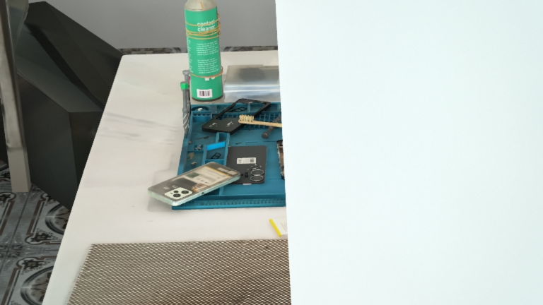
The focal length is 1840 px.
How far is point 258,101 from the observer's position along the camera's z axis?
3.583 meters

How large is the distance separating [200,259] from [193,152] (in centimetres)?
42.3

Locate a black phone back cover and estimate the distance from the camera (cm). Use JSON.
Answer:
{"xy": [250, 155], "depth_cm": 335.7}

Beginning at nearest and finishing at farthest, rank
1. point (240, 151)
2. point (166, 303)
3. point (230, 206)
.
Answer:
point (166, 303) → point (230, 206) → point (240, 151)

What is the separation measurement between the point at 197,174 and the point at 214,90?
395 millimetres

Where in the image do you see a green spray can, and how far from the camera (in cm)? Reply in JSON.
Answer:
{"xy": [199, 31], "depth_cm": 355.2}

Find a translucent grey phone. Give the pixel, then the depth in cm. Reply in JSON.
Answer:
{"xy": [177, 193], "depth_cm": 317.0}

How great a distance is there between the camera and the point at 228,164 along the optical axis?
10.902 ft

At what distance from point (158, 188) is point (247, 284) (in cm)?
35.7

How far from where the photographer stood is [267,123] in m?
3.464

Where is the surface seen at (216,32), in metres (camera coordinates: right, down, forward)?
(-0.106, -0.234, 3.564)

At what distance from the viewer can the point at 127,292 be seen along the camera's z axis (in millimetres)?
2904

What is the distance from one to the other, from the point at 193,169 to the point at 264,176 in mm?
126

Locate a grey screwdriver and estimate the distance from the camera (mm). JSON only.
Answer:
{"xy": [185, 111], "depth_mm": 3397}

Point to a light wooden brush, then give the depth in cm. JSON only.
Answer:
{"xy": [247, 118], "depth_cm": 347.4}

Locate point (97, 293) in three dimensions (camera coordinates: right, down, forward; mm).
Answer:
(-276, 223, 2905)

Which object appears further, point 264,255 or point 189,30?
point 189,30

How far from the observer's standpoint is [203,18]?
11.619 feet

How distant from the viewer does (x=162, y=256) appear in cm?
301.3

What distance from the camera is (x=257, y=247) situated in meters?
3.026

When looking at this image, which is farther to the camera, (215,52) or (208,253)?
(215,52)

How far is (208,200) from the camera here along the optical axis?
3192mm
